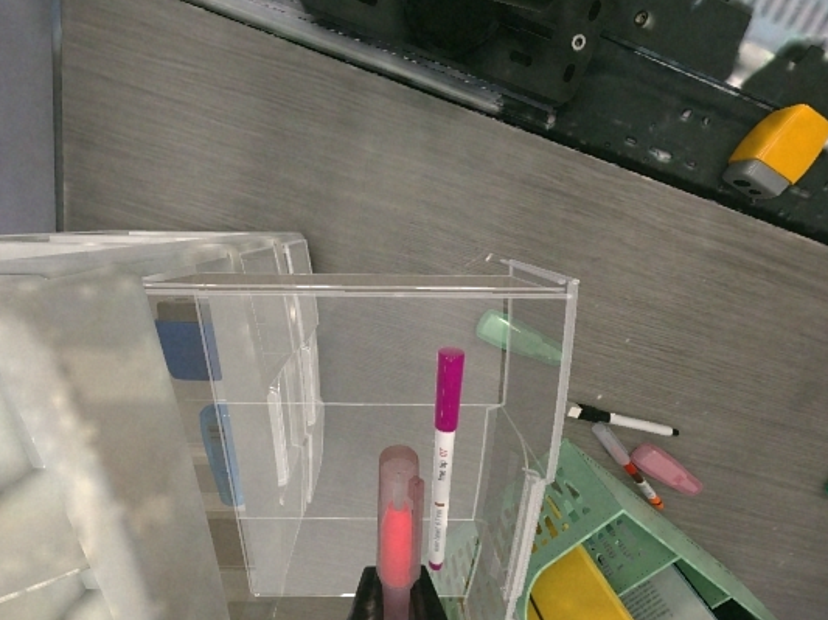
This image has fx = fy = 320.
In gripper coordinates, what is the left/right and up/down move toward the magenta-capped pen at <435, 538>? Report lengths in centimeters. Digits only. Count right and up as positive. 2.4, -2.1
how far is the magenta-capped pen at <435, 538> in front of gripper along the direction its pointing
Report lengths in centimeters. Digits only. 7.2
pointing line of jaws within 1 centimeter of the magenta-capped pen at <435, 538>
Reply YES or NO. NO
